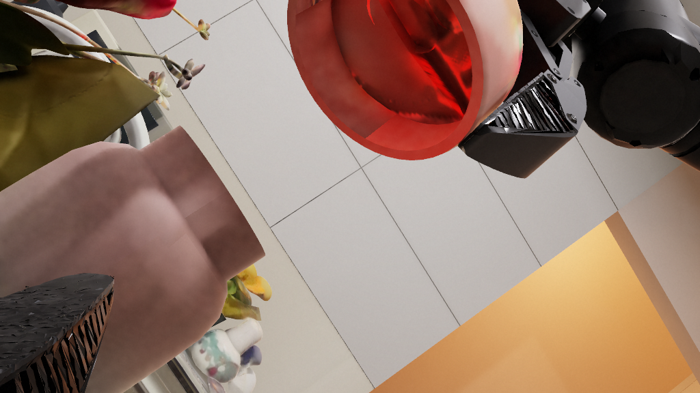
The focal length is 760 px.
(1) Checking: how far is pixel 258,79 from my camera right now?
A. 215.2 cm
B. 357.4 cm
Solution: A
(2) Can you measure pixel 46,95 to pixel 461,70?
A. 20.7 cm
B. 14.8 cm
Solution: A
(3) How far away does pixel 461,70 sit from the point where this was shot?
A. 43.1 cm
B. 18.7 cm
C. 28.4 cm
Solution: C
(4) Which is closest to the camera between pixel 157,34 and pixel 525,92?
A. pixel 525,92
B. pixel 157,34
Solution: A
(5) Which lies at a shorter distance from the camera: pixel 564,53 or pixel 257,131?
A. pixel 257,131
B. pixel 564,53
Solution: B
(6) From pixel 525,92, how far is pixel 564,53?
A. 9.1 cm
B. 6.3 cm
Solution: A
(7) Estimate how far from the lens pixel 46,95 is.
A. 36.9 cm
B. 158.6 cm
C. 76.5 cm
Solution: A
